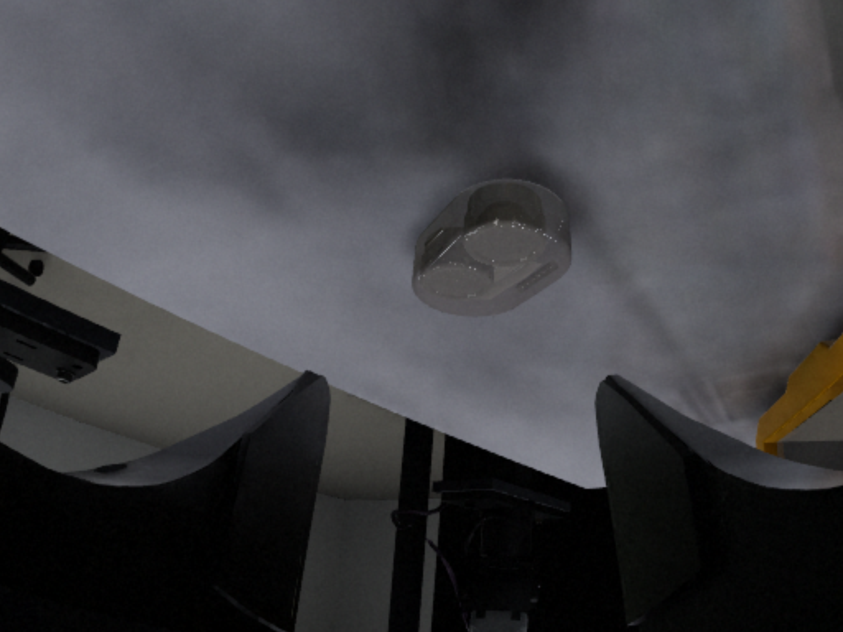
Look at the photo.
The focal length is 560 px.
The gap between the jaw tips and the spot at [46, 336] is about 245 millimeters.
